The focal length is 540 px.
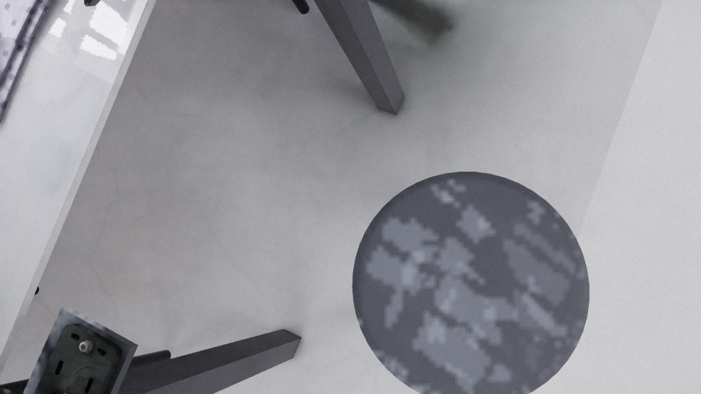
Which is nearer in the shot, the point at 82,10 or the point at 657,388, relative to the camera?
the point at 82,10

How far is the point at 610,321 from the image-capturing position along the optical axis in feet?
3.720

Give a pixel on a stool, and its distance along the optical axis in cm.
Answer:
(493,293), 75.3 cm

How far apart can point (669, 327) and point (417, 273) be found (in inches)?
26.14

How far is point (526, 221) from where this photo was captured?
757 millimetres

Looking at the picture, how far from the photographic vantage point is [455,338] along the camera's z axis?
0.756 m

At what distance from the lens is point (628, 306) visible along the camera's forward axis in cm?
113.1

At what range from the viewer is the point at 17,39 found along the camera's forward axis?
0.635m

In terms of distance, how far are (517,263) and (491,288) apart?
0.049 metres

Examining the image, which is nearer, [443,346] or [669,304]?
[443,346]

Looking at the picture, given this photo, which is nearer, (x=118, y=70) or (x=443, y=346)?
(x=118, y=70)

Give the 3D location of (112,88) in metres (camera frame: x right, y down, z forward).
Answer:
(-0.268, -0.122, 0.611)

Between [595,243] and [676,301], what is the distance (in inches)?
7.45

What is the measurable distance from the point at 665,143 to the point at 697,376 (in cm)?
47.8

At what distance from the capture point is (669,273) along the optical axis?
1122mm

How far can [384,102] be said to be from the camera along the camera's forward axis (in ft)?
4.018

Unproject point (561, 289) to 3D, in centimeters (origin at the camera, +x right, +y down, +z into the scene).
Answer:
(28.6, 12.4, 73.4)

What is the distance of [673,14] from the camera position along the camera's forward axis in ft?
3.915
